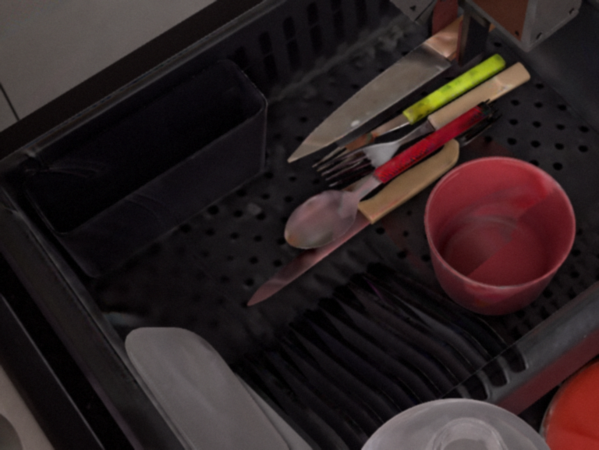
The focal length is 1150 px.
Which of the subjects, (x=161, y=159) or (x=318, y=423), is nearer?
(x=318, y=423)

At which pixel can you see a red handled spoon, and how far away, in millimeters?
(334,220), 886 millimeters

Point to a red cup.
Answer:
(527,237)

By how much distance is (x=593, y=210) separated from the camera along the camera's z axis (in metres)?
0.883

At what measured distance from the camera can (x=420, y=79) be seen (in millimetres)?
768

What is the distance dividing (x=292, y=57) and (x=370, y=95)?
16.6 cm

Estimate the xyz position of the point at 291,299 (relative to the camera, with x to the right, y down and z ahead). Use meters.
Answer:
(-0.006, 0.056, 0.866)

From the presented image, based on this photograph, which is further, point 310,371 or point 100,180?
point 100,180

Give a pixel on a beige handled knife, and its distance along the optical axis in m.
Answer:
[430, 168], 0.896 m

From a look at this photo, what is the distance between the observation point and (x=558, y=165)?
2.964ft

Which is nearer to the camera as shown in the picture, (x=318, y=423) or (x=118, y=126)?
(x=318, y=423)

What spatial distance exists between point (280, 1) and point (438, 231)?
0.209m

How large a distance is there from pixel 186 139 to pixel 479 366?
30.1 cm

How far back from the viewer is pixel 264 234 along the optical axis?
89.2 centimetres

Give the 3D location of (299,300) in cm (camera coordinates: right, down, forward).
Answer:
(0.0, 5.6, 86.5)

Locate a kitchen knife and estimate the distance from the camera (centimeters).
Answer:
[350,119], 76.1 centimeters

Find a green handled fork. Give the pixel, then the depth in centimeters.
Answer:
(432, 105), 92.7 centimeters

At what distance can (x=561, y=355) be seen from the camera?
0.747 meters

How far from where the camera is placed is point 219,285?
0.875 m

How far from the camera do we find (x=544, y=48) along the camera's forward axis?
3.016ft

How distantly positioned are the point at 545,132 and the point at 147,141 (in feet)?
1.029

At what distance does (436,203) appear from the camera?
0.827 m

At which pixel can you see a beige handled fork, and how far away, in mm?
(378,153), 916 mm
